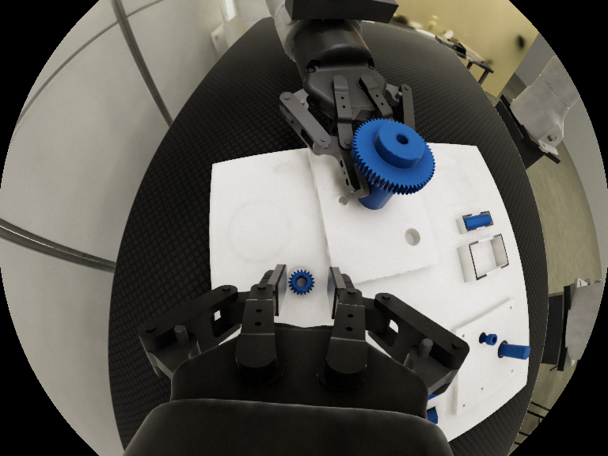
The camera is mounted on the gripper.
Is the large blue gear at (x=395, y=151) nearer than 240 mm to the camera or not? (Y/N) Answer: Y.
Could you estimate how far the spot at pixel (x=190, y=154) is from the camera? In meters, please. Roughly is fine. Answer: Around 0.24 m.
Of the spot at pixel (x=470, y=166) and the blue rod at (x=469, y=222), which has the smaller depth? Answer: The blue rod at (x=469, y=222) is closer to the camera.
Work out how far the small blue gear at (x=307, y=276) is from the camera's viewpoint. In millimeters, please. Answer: Its depth is about 163 mm.
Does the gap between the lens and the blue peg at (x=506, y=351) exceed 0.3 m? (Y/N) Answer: N.
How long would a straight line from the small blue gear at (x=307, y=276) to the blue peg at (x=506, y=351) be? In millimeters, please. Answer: About 247 mm apart.
